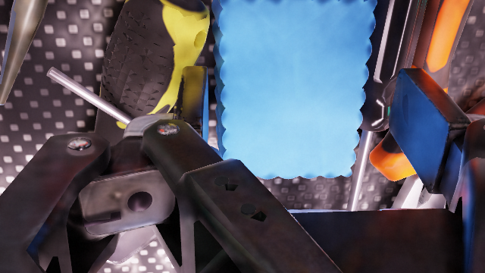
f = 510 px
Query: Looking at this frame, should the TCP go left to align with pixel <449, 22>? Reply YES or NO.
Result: NO
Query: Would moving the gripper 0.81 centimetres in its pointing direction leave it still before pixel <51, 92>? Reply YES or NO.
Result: YES
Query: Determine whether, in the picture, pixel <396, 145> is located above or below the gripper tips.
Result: Pixel <396, 145> appears below the gripper tips in the picture.
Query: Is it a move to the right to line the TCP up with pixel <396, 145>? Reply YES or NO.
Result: YES
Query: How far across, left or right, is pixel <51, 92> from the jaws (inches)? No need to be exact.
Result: It comes to 3 inches to the left.
